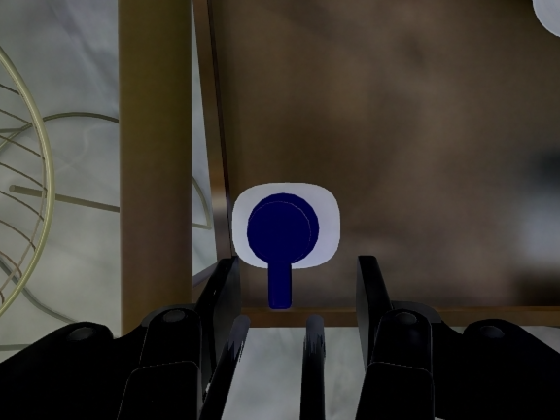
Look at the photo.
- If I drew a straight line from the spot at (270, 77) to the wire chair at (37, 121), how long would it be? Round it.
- about 31 cm
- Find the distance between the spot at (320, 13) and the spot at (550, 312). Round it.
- about 28 cm
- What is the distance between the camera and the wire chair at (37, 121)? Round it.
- about 48 cm
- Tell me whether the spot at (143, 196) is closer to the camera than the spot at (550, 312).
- yep
